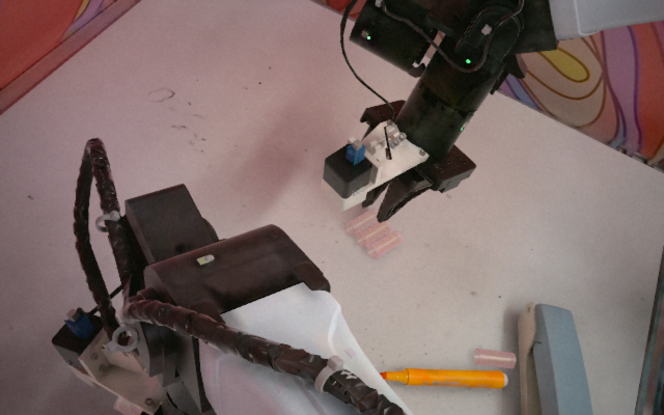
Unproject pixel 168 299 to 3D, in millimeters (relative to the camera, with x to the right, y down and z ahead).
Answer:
(-73, 41, 308)

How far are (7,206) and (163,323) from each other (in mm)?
426

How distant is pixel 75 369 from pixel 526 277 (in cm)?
45.8

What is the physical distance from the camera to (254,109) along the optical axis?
0.783 meters

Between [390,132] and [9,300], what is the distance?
0.356 metres

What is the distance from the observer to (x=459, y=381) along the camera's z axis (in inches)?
24.46

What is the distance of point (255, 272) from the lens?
0.316 meters

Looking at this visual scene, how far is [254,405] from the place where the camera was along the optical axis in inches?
10.69

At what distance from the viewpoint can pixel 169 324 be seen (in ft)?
0.934

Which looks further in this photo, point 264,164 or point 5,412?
point 264,164

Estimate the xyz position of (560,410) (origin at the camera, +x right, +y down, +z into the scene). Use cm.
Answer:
(19.0, 16.9, 57.0)

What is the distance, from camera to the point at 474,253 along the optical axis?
0.730 meters

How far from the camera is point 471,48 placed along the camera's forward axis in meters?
0.520

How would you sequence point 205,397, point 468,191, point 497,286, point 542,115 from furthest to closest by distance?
point 542,115
point 468,191
point 497,286
point 205,397

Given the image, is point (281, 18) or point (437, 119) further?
point (281, 18)

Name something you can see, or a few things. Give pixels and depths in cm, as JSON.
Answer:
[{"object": "translucent pen cap", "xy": [483, 358], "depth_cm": 64.1}, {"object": "stapler", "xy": [550, 389], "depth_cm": 59.2}]

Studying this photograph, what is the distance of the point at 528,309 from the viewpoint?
66.8cm

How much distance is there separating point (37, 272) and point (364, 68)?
18.12 inches
